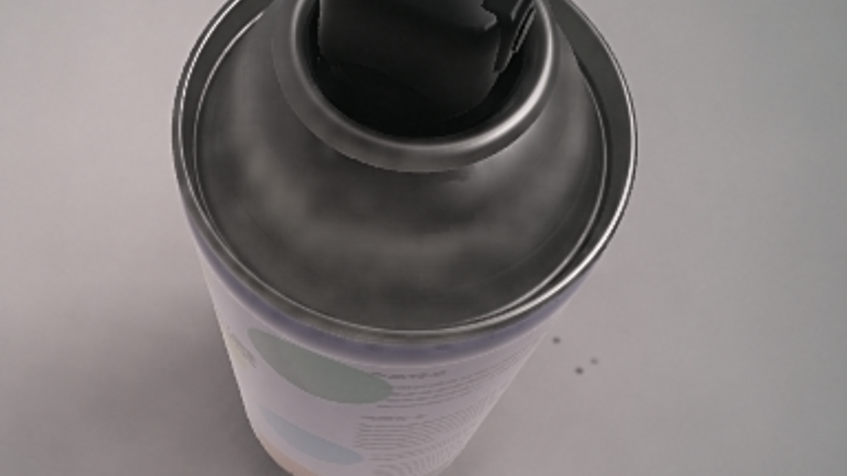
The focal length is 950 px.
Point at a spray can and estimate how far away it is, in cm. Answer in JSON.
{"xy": [378, 166], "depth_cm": 10.0}
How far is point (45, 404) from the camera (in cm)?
24.2
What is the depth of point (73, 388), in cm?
24.3
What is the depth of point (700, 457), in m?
0.23
